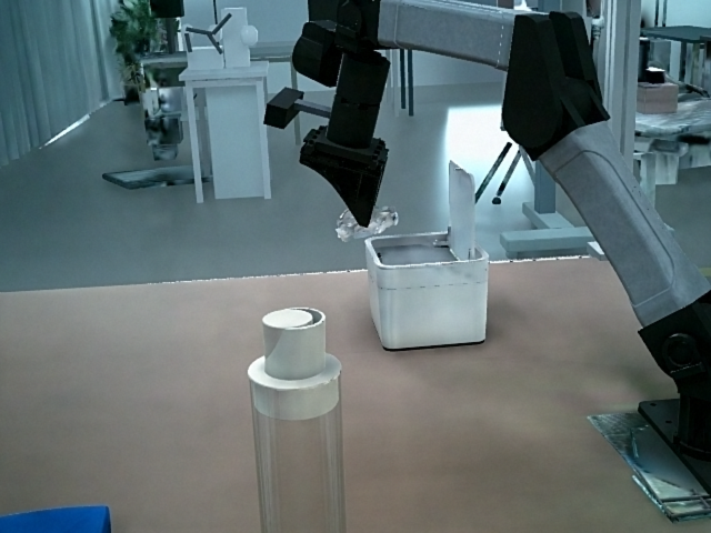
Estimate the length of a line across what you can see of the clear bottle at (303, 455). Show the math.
Actual size ≈ 5.8 cm
Edges: (254, 458), (344, 453)
Apparent size = √((344 - 254)² + (458 - 453)²) = 90 px
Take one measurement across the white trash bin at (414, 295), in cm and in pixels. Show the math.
Actual size ≈ 15.6 cm
Edges: (366, 260), (484, 250)
Apparent size = √((484 - 366)² + (260 - 250)²) = 118 px
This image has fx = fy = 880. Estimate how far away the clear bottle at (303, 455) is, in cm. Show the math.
Depth = focal length × actual size / apparent size = 880 × 5.8 / 90 = 56.7 cm
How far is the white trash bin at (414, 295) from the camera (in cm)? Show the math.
Depth = focal length × actual size / apparent size = 880 × 15.6 / 118 = 116.3 cm
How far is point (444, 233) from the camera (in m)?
1.250
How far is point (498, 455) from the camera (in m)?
0.880
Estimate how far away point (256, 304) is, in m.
1.344
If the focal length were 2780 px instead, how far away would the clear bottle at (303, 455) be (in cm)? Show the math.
Depth = focal length × actual size / apparent size = 2780 × 5.8 / 90 = 179.2 cm
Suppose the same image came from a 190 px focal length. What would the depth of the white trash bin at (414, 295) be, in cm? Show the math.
Depth = focal length × actual size / apparent size = 190 × 15.6 / 118 = 25.1 cm
